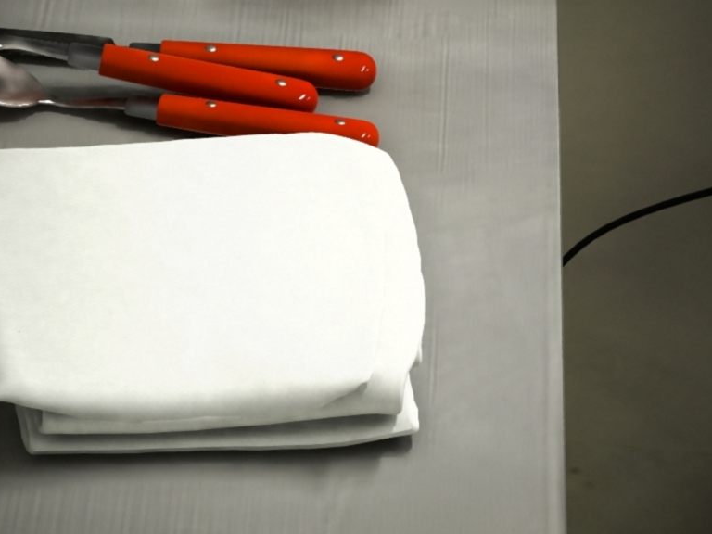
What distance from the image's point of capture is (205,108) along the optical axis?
3.982 feet

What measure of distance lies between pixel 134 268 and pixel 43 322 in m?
0.043

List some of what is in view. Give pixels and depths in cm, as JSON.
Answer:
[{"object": "small white cloth", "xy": [74, 315], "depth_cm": 108.0}, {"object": "orange handled fork", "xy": [254, 92], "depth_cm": 122.4}]

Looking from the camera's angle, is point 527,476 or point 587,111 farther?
point 587,111

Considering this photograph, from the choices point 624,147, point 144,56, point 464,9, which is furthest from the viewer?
point 624,147

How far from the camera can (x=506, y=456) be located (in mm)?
1080

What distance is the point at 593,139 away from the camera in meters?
2.883

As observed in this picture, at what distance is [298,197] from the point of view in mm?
1134

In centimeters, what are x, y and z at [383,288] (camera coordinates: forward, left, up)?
(109.7, -1.0, -0.8)

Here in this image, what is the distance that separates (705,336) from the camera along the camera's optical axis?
2659 millimetres

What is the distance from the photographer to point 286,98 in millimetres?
1225

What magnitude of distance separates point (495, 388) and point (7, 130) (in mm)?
231

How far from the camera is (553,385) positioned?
1114 millimetres

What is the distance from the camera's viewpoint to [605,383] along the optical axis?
8.525ft

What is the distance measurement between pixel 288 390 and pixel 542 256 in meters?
0.157

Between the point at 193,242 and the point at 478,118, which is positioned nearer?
the point at 193,242

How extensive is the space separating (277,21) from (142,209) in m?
0.187

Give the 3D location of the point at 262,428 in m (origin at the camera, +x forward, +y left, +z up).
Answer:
(1.068, 0.032, -0.055)
